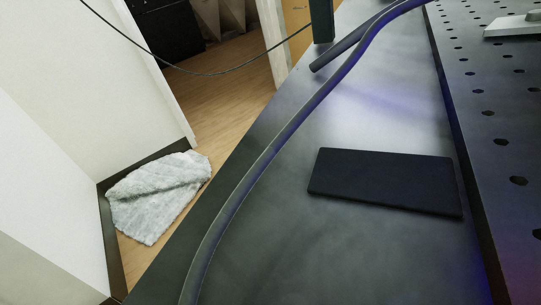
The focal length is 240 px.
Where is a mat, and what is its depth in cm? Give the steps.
Location: (144, 201)
Endpoints: (119, 230), (188, 150)
Span in the image = √((188 − 119)² + (230 − 150)²) = 106 px
Actual span ≈ 61.7 cm
Distance from the camera = focal length × actual span ÷ span in the image = 240 × 61.7 ÷ 106 = 139.7 cm
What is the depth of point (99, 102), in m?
1.240
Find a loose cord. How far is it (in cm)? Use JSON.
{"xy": [191, 286], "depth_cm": 7.4}
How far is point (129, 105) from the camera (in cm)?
132.4
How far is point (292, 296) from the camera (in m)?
0.094
